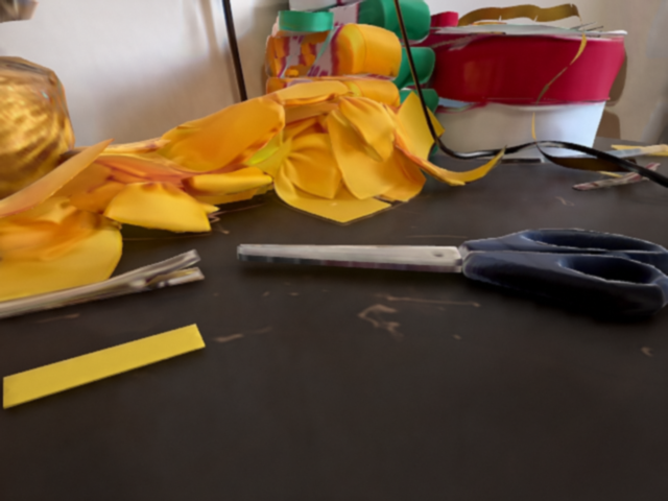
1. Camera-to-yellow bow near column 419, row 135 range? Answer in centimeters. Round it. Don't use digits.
Thirty centimetres.
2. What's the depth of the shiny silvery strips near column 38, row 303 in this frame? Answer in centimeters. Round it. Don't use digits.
Thirteen centimetres.
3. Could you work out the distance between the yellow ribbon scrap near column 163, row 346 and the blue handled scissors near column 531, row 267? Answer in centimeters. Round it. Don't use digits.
Eleven centimetres.
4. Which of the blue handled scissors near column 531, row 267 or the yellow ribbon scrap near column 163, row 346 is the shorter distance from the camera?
The yellow ribbon scrap.
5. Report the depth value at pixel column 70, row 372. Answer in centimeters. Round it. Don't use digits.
Ten centimetres.
